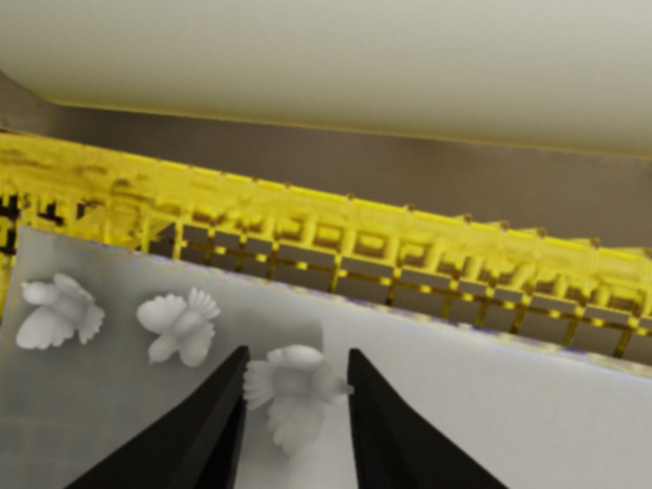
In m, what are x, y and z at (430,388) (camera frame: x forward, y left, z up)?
(0.129, -0.040, -0.057)

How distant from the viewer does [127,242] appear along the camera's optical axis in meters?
0.125

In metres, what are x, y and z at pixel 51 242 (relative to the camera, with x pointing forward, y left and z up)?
(0.114, 0.111, 0.001)

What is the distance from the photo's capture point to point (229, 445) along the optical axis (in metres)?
0.083

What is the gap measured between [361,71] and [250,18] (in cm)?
3.5

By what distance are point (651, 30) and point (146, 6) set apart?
0.135 m

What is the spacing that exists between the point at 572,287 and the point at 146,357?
170mm

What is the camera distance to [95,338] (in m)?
0.121

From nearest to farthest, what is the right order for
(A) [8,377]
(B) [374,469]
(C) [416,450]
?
1. (C) [416,450]
2. (B) [374,469]
3. (A) [8,377]

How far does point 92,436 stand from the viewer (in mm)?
120

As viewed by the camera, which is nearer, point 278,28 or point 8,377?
point 278,28

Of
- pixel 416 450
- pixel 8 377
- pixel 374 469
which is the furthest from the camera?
pixel 8 377

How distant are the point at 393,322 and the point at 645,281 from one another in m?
0.094

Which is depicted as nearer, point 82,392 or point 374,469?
point 374,469

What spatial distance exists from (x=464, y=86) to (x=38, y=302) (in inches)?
6.61

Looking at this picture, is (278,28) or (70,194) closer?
(278,28)

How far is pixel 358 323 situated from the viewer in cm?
12.4

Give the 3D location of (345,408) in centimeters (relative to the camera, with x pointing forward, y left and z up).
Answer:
(12.7, -0.7, -6.6)

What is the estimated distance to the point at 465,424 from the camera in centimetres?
13.1

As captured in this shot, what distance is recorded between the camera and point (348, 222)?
122 mm

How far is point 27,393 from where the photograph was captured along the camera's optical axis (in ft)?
0.378

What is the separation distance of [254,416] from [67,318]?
8.5 cm

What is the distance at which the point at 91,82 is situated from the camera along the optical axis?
104 millimetres
